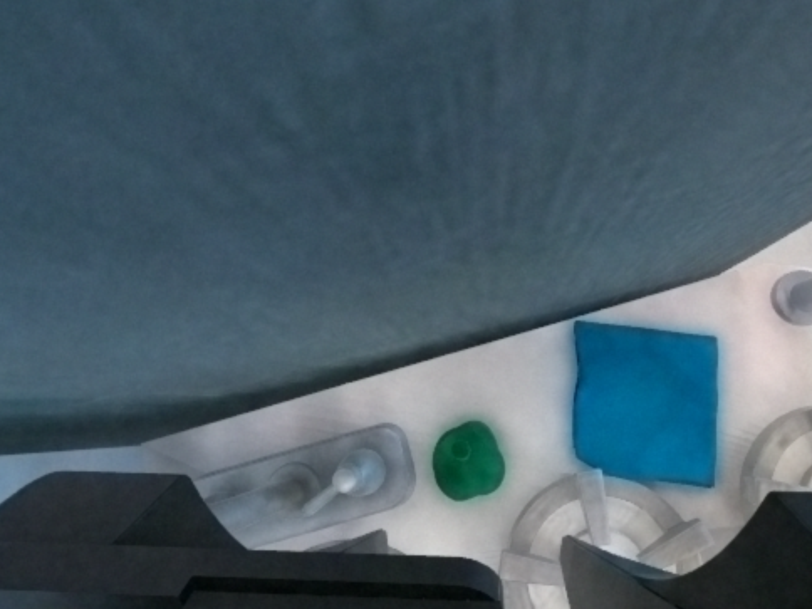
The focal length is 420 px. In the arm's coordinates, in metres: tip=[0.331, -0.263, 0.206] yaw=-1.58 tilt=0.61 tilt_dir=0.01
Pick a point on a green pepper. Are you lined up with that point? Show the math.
Green pepper: pixel (465, 450)
Where the gripper would land if it went straight down: (478, 488)
Gap right in the image ≈ -0.008 m
Gap up in the image ≈ 0.025 m
Image right, in the arm's axes = (cos(yaw), sin(yaw)) = (cos(-1.58), sin(-1.58)) = (-0.009, -1.000)
Image up, in the arm's axes = (-sin(yaw), cos(yaw)) = (1.000, -0.009)
Move = gap right * image right + gap up * image up = -0.008 * (-0.009, -1.000) + 0.025 * (1.000, -0.009) = (0.025, 0.008) m
Goal = tip + move = (0.331, -0.263) + (0.025, 0.008) = (0.356, -0.255) m
Distance to move = sqrt(0.025^2 + 0.008^2) = 0.026 m
Lined up (within 0.02 m)? 0.026 >= 0.02, so no
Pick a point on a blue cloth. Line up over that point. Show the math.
Blue cloth: pixel (628, 369)
Where the gripper would land if it went straight down: (478, 488)
Gap right in the image ≈ 0.105 m
Gap up in the image ≈ 0.081 m
Image right, in the arm's axes = (cos(yaw), sin(yaw)) = (cos(-1.58), sin(-1.58)) = (-0.009, -1.000)
Image up, in the arm's axes = (-sin(yaw), cos(yaw)) = (1.000, -0.009)
Move = gap right * image right + gap up * image up = 0.105 * (-0.009, -1.000) + 0.081 * (1.000, -0.009) = (0.080, -0.106) m
Goal = tip + move = (0.331, -0.263) + (0.080, -0.106) = (0.411, -0.369) m
Distance to move = sqrt(0.080^2 + (-0.106)^2) = 0.133 m
Lined up to begin with (within 0.02 m)? 0.133 >= 0.02, so no
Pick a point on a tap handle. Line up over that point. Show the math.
Tap handle: pixel (356, 482)
Where the gripper would land if it went straight down: (478, 488)
Gap right in the image ≈ -0.070 m
Gap up in the image ≈ 0.006 m
Image right, in the arm's axes = (cos(yaw), sin(yaw)) = (cos(-1.58), sin(-1.58)) = (-0.009, -1.000)
Image up, in the arm's axes = (-sin(yaw), cos(yaw)) = (1.000, -0.009)
Move = gap right * image right + gap up * image up = -0.070 * (-0.009, -1.000) + 0.006 * (1.000, -0.009) = (0.007, 0.070) m
Goal = tip + move = (0.331, -0.263) + (0.007, 0.070) = (0.338, -0.193) m
Distance to move = sqrt(0.007^2 + 0.070^2) = 0.070 m
Lined up to begin with (within 0.02 m)? 0.070 >= 0.02, so no
